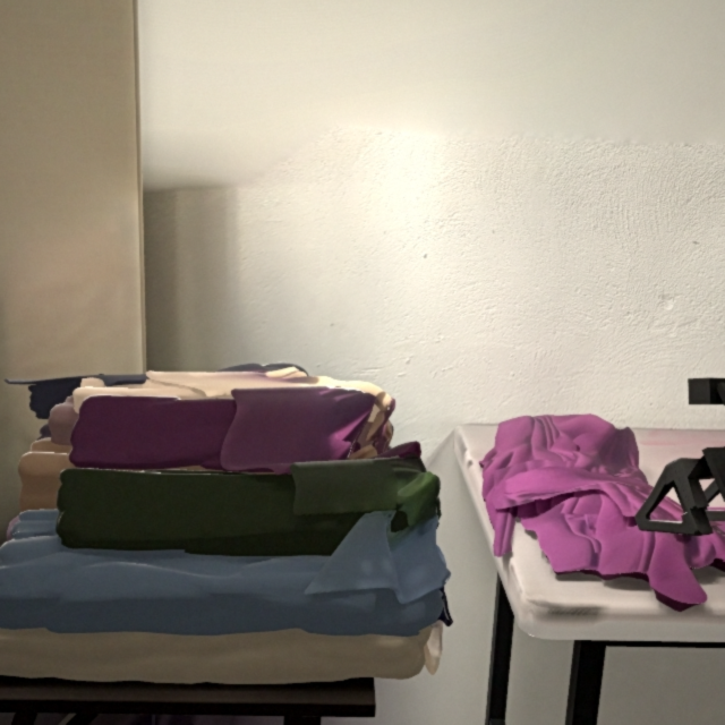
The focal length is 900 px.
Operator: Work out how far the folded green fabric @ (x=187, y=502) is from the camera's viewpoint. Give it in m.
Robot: Close to 0.894 metres.
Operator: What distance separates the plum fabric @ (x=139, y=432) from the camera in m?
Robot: About 0.966 metres from the camera.
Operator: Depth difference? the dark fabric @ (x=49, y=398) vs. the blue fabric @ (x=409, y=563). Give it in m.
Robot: My estimate is 0.221 metres.
